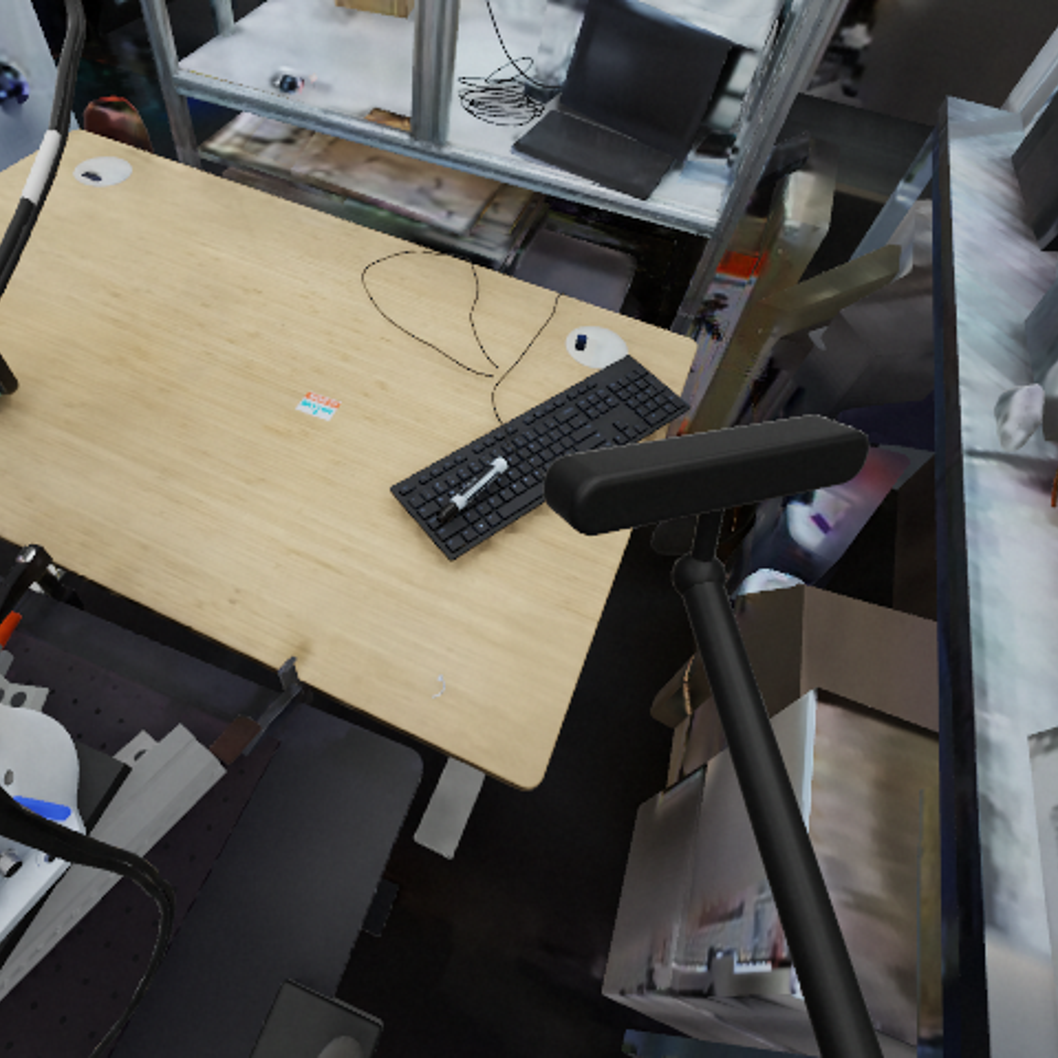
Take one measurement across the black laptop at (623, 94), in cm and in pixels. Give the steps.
True span: about 35.6 cm
Edge pixels: (587, 180), (661, 9)
Span in pixels = sqrt((661 - 587)^2 + (180 - 9)^2) = 186 px
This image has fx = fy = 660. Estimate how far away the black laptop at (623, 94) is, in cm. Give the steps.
Distance from the camera = focal length * true span / span in pixels = 660 * 35.6 / 186 = 126.3 cm
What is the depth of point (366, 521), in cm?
81.7
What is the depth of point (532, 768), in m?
0.667
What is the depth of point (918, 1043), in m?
0.608
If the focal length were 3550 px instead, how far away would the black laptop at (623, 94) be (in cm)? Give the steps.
Distance from the camera = focal length * true span / span in pixels = 3550 * 35.6 / 186 = 679.5 cm
